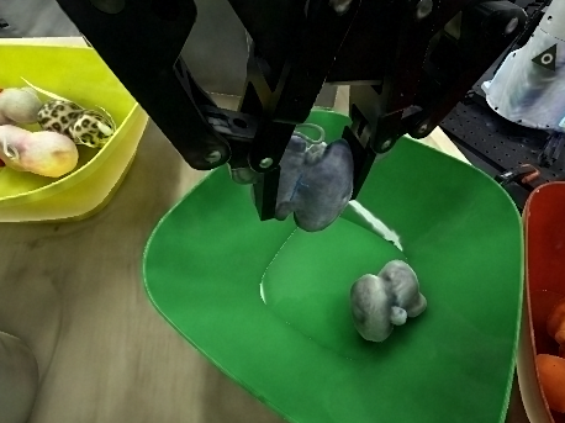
Prompt: From the camera, how far is the grey plush animal at pixel (396, 305)? [cm] Tell me briefly.
Response: 19.4 centimeters or so.

Prompt: Estimate the actual length of the grey plush animal at pixel (396, 305). [cm] Tell me briefly.
Response: 5.2 centimeters, roughly.

